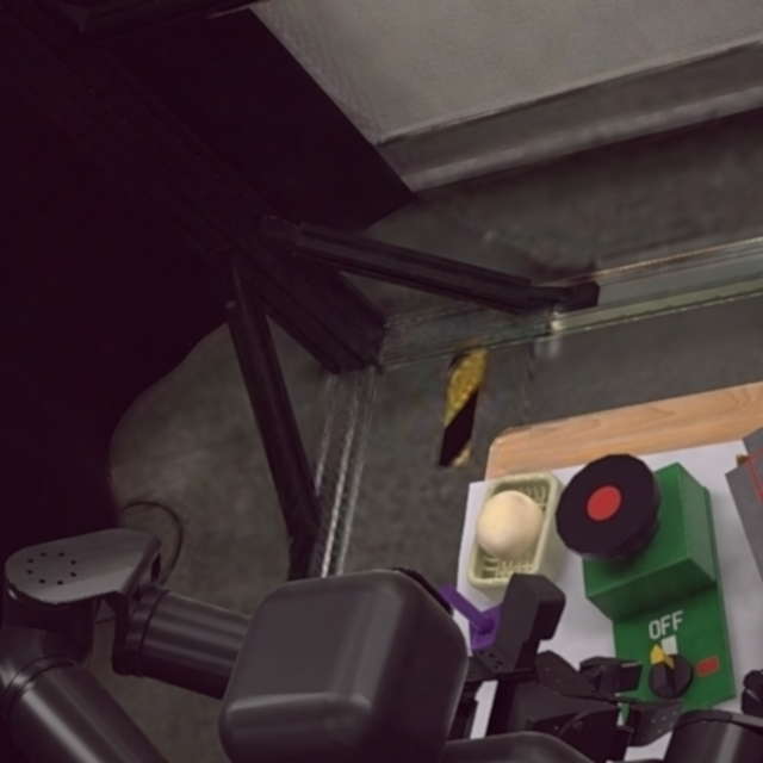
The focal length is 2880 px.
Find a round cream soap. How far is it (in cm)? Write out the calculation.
Position in the image: (515, 514)
Edges: (485, 550), (533, 501)
Apparent size = sqrt((533 - 485)**2 + (550 - 501)**2) = 69 px
Physical size ~ 6.6 cm
Depth = focal length * physical size / apparent size = 2880 * 6.6 / 69 = 275.5 cm
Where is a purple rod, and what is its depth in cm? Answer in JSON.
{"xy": [448, 593], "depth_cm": 270.5}
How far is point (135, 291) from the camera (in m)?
4.12
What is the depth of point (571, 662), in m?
2.71
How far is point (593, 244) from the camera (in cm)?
387.1
